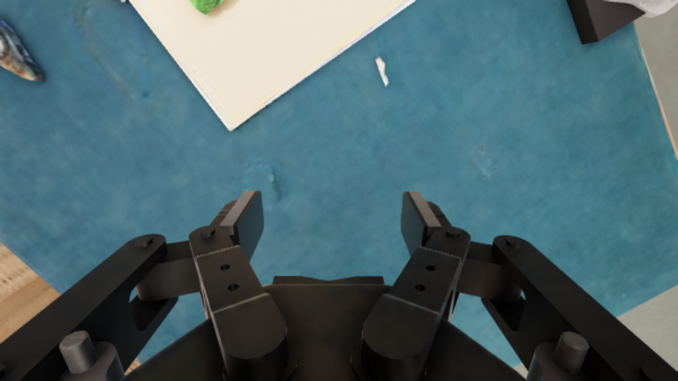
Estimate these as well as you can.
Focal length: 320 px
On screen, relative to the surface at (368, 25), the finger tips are lower.
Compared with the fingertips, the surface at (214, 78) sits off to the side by 4.7 in left.
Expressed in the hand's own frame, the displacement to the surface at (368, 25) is 1.3 in right, 3.8 in up and 8.0 in forward.
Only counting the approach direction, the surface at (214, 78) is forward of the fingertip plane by 7.7 in.
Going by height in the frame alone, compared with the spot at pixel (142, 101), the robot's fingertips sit lower.
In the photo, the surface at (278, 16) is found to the left of the gripper.
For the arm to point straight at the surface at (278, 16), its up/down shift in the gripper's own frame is 4.1 in up.
